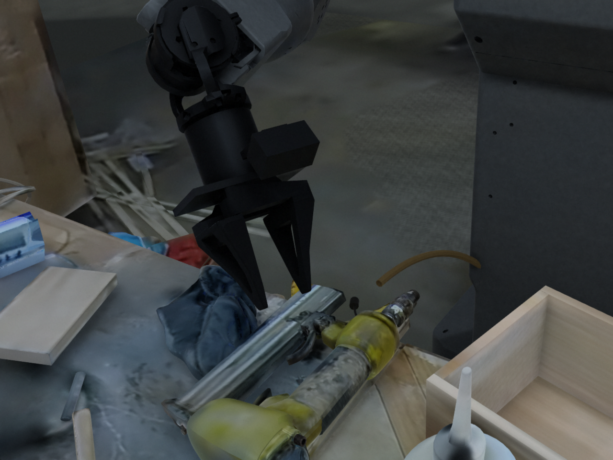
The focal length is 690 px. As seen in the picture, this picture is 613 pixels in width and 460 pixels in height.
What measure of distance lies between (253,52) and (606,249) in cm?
40.5

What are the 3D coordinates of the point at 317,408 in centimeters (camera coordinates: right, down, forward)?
(0.9, 14.7, 56.9)

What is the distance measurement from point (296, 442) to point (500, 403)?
0.20 m

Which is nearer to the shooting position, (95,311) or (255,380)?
(255,380)

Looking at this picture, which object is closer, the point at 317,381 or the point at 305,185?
the point at 305,185

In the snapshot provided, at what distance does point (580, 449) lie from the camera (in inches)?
22.52

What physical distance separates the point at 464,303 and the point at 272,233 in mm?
735

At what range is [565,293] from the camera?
759mm

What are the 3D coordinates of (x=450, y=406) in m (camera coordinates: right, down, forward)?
(0.107, 0.131, 0.511)

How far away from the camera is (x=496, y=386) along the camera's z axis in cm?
59.0

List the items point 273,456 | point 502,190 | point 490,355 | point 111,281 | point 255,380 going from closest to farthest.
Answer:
point 273,456 < point 490,355 < point 255,380 < point 502,190 < point 111,281

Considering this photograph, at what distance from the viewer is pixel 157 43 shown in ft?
1.75

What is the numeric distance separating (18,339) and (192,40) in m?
0.37

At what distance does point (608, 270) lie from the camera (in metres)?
0.71

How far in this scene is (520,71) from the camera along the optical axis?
2.158ft

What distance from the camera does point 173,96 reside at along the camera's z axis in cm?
59.1

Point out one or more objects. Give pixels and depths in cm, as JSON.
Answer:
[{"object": "small wooden block", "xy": [41, 311], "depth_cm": 74.2}]

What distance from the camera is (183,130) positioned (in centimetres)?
56.0
